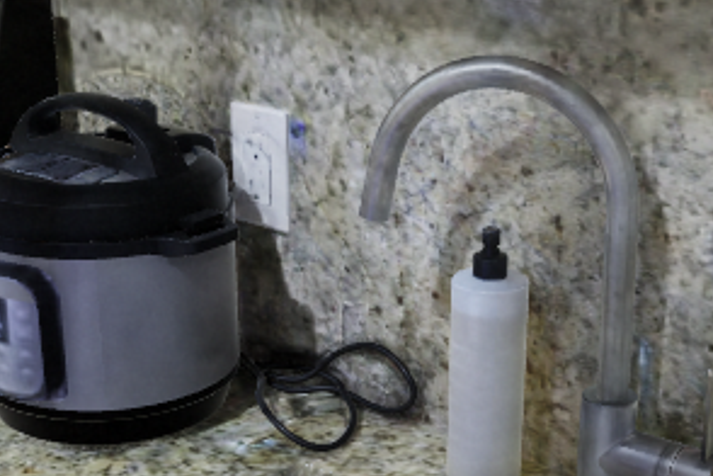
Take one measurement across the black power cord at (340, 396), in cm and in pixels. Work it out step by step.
Physical size ~ 14.2 cm
Opposite edges: (257, 402), (416, 392)
Apparent size = sqrt((416 - 257)**2 + (402 - 392)**2) = 159 px
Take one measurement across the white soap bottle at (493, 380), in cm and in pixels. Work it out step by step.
Physical size ~ 6.0 cm
Opposite edges: (448, 379), (523, 381)
Apparent size = sqrt((523 - 448)**2 + (381 - 379)**2) = 75 px
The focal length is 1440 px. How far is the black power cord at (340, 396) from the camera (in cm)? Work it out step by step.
Depth = focal length * physical size / apparent size = 1440 * 14.2 / 159 = 128.6 cm
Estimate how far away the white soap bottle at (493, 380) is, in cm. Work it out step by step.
Depth = focal length * physical size / apparent size = 1440 * 6.0 / 75 = 115.2 cm
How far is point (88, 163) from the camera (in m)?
1.227
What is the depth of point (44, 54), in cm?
142.0
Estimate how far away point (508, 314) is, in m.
1.124
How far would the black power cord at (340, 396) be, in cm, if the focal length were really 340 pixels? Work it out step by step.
Depth = focal length * physical size / apparent size = 340 * 14.2 / 159 = 30.4 cm
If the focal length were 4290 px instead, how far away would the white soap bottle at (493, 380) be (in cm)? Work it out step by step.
Depth = focal length * physical size / apparent size = 4290 * 6.0 / 75 = 343.2 cm
